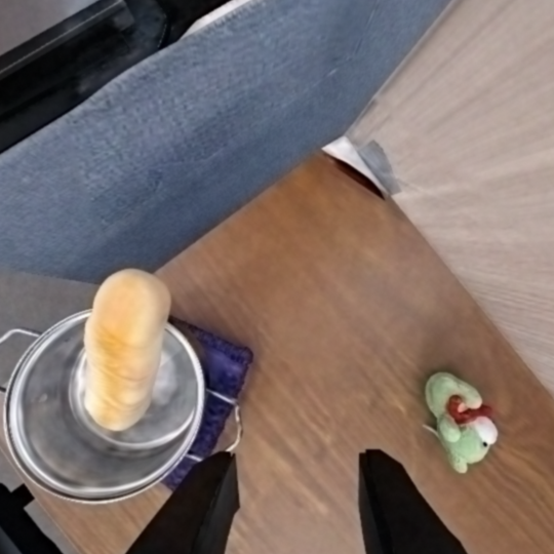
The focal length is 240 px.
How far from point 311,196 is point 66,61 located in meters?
0.195

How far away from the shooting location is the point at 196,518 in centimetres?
6.7

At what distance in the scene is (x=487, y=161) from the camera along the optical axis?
0.105 meters

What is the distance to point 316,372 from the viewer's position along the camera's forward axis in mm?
186

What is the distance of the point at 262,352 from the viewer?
0.191m

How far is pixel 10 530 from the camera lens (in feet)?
0.791

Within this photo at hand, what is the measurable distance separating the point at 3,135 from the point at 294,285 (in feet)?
0.753

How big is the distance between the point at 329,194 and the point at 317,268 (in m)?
0.063

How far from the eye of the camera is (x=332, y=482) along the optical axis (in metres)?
0.180

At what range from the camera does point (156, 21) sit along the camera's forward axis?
0.199m

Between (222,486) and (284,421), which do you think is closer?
(222,486)

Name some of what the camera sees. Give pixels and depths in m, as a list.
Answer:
- baguette (130, 342): 0.121 m
- green plush toy (468, 425): 0.151 m

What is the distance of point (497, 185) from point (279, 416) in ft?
0.672

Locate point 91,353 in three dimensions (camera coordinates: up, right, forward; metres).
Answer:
(-0.036, -0.081, 0.128)

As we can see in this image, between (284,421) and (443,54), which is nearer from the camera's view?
(443,54)

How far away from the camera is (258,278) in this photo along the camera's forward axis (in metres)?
0.195

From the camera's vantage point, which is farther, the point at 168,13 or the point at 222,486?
the point at 168,13

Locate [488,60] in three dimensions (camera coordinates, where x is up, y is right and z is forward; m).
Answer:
(0.086, 0.087, 0.082)
